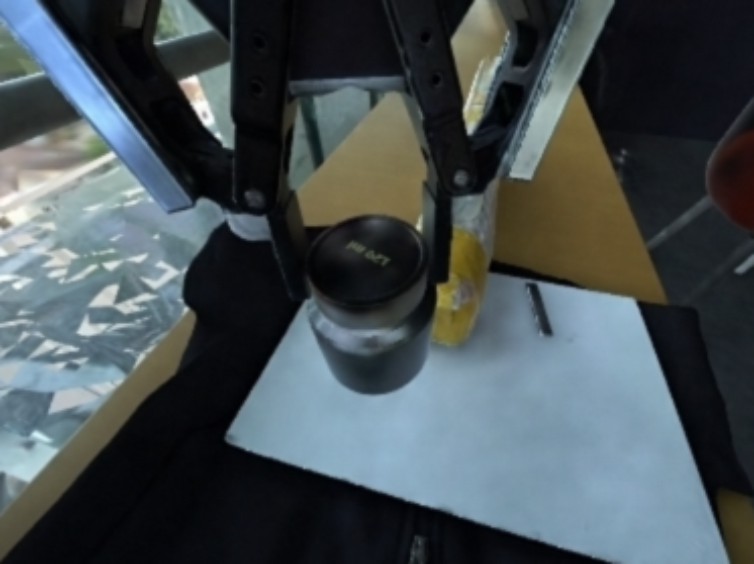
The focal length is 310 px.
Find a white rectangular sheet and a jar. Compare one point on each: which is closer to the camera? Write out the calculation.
White rectangular sheet: pixel (510, 445), depth ≈ 20.4 cm
Jar: pixel (354, 354), depth ≈ 12.1 cm
Compare the depths: 12.1 < 20.4
Closer to the camera: jar
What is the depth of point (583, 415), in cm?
21.8
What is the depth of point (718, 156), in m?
0.982
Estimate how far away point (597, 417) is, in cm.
21.7
